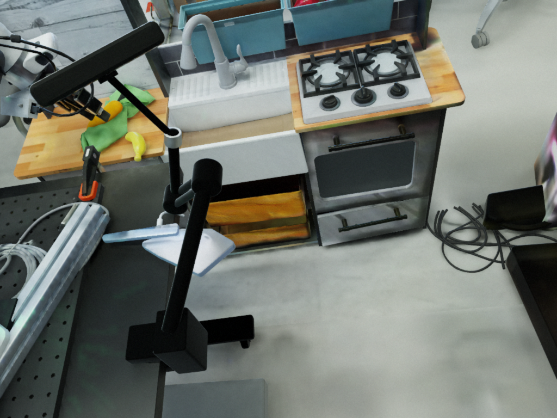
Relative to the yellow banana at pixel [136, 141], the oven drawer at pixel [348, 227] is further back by 27 cm.
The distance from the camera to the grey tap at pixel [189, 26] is 102 cm.
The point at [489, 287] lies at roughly 136 cm from the camera.
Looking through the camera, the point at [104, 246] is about 76 cm away.
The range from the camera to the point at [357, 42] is 122 cm.
